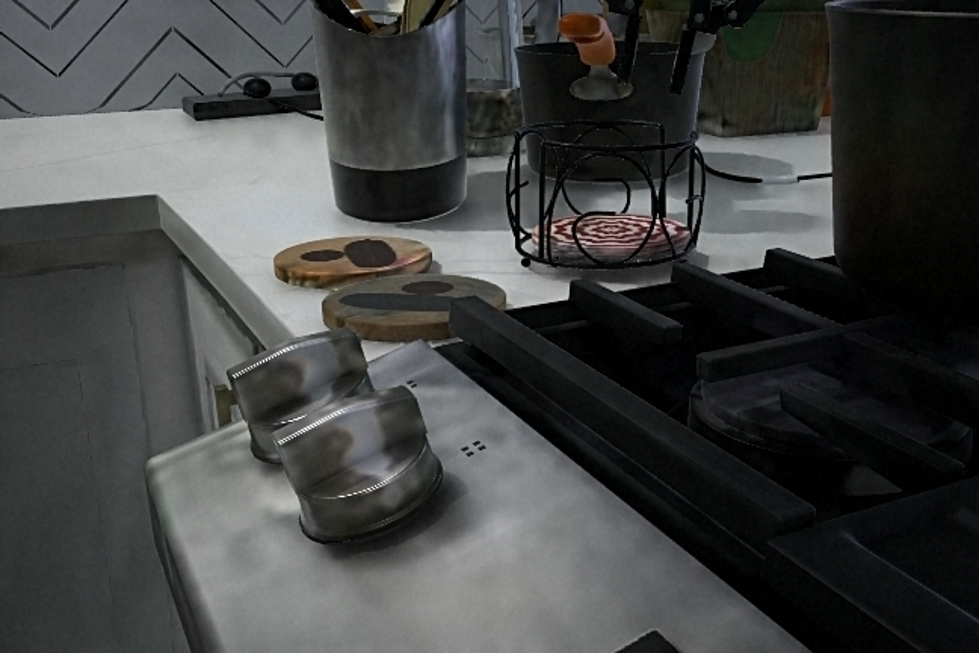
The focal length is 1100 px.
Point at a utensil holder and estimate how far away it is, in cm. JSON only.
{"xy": [423, 159], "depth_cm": 79.7}
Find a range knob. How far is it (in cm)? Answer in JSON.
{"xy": [357, 493], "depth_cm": 37.0}
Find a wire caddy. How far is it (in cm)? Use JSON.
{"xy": [659, 207], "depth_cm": 64.6}
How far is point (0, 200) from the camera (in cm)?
90.9
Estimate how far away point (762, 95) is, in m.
1.209
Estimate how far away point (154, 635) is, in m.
1.055
